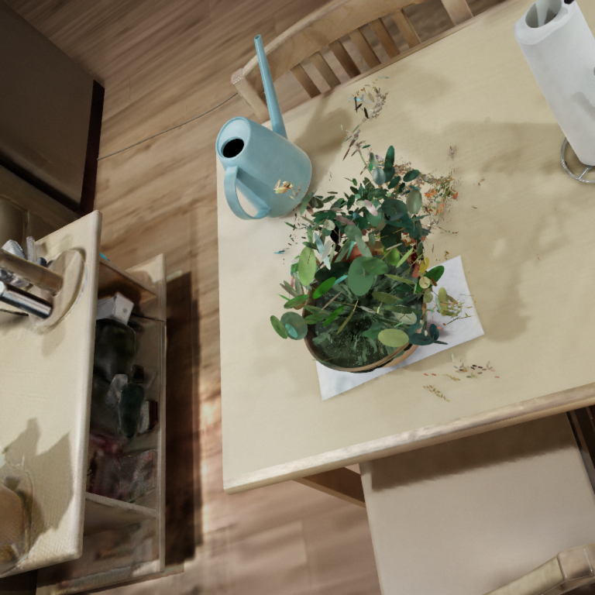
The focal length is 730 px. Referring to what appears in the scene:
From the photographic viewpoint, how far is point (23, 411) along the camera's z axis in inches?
82.81

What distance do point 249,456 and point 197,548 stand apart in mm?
1012

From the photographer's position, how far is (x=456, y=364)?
1.084m

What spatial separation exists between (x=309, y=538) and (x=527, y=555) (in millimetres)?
832

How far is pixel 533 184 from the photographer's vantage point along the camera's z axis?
1.136 metres

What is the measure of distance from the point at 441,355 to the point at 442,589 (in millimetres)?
438

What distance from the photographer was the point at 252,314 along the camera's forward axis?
4.401 ft

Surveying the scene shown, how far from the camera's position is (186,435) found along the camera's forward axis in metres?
2.291

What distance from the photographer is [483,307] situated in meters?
1.098

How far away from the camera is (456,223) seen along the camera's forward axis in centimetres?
118.3

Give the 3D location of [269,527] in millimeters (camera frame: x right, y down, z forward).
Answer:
(-77, 628, 2001)

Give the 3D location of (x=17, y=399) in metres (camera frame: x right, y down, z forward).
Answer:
(-0.817, 0.297, 2.142)

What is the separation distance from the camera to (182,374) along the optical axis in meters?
2.405

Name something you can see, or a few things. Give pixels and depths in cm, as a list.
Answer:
- blue watering can (266, 155): 130.1 cm
- dining chair (323, 27): 142.4 cm
- plant (392, 290): 109.6 cm

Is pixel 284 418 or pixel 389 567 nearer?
pixel 284 418

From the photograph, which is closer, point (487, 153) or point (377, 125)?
point (487, 153)

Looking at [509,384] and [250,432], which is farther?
[250,432]

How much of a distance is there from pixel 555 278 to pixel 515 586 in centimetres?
44.0
